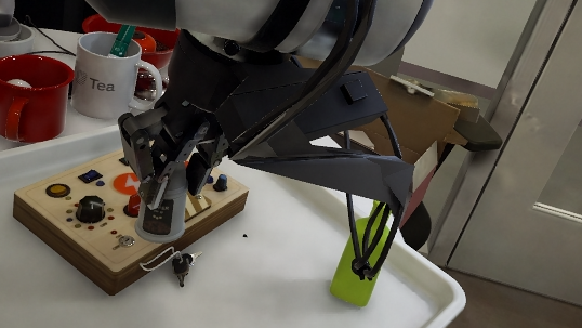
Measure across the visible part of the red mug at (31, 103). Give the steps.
Real size ≈ 11.4 cm
Edge pixels: (31, 55), (31, 142)
Size in pixels = 142 - 55 = 87 px
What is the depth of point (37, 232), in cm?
53.1
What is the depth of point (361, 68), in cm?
120.9
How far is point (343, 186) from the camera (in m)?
0.304
